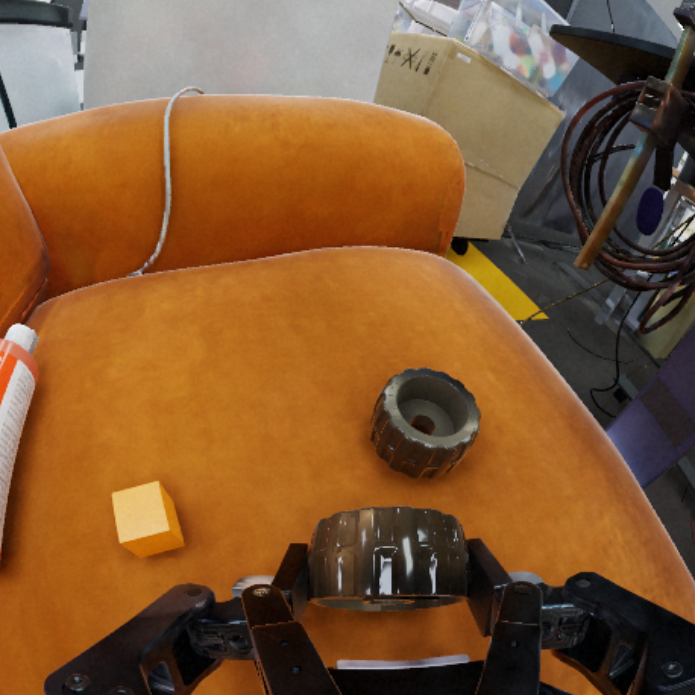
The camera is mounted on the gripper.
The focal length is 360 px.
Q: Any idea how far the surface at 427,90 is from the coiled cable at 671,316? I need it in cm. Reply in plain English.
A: My estimate is 98.7 cm.
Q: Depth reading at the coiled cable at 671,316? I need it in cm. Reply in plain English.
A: 21.8 cm or so.
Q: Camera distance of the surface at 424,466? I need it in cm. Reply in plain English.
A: Approximately 17.9 cm.
